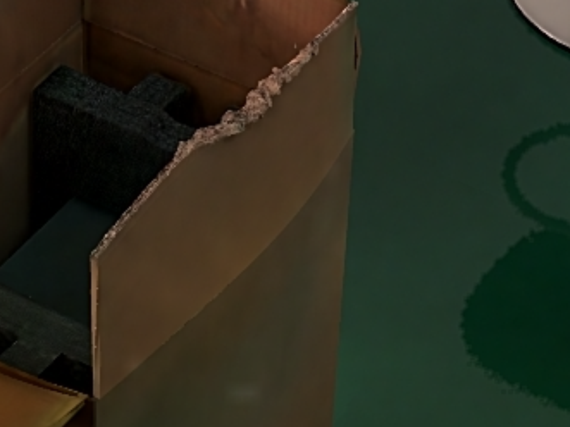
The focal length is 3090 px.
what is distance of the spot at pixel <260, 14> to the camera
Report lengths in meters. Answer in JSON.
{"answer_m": 2.65}

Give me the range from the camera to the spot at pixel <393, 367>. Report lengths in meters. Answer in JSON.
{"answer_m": 3.53}

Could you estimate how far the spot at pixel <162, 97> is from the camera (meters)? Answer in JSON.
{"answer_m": 2.73}

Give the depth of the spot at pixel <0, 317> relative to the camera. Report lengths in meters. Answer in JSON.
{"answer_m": 2.51}

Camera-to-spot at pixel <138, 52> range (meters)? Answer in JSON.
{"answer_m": 2.75}

